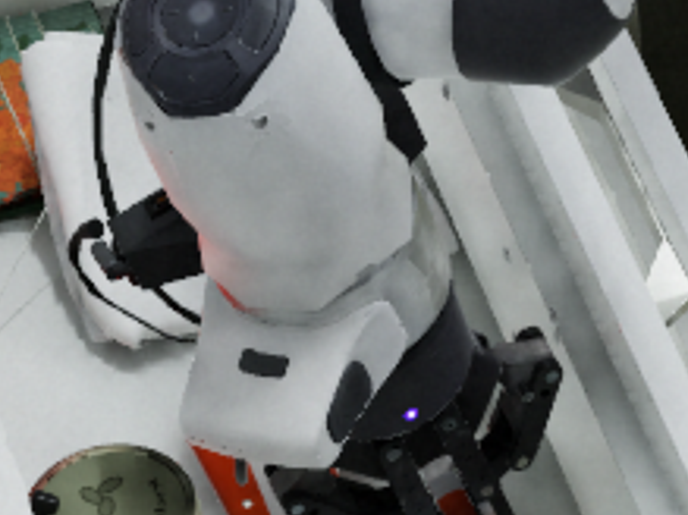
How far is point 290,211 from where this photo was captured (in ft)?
6.991

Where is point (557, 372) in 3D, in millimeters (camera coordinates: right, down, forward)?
(86, 46, 2295)

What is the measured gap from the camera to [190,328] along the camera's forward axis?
98.30 inches

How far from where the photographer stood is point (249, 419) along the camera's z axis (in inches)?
85.81

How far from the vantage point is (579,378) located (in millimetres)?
2328

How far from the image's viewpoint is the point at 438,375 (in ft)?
7.340

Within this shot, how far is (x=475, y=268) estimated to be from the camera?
251.4 cm

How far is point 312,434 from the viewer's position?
2167mm

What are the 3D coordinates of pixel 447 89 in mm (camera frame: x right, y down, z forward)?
(45, -73, 2450)

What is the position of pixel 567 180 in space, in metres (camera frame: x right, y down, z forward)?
(0.093, -0.032, 2.358)

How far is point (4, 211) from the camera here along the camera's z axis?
101.06 inches

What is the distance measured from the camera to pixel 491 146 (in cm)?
242.3
